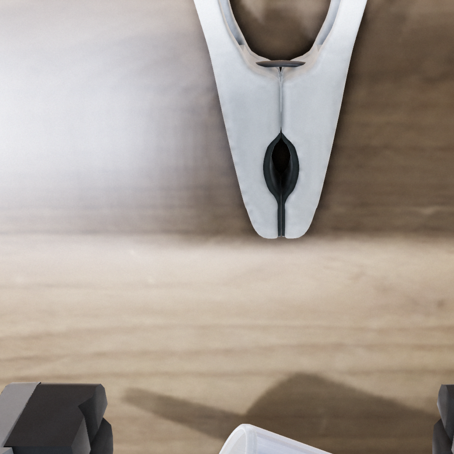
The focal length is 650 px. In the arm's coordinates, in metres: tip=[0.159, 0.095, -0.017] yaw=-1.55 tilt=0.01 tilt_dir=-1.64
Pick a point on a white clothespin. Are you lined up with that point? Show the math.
White clothespin: at (249, 89)
Going straight down, the gripper lands at: (274, 266)
Error right in the image ≈ -0.004 m
Error up in the image ≈ 0.045 m
Image right, in the arm's axes = (cos(yaw), sin(yaw)) = (cos(-1.55), sin(-1.55)) = (0.021, -1.000)
Image up, in the arm's axes = (-sin(yaw), cos(yaw)) = (1.000, 0.021)
Move = error right * image right + error up * image up = -0.004 * (0.021, -1.000) + 0.045 * (1.000, 0.021) = (0.045, 0.005) m
Target = tip + move = (0.159, 0.095) + (0.045, 0.005) = (0.204, 0.100) m
Distance to move = sqrt(0.045^2 + 0.005^2) = 0.045 m
Lined up (within 0.02 m)? 0.045 >= 0.02, so no
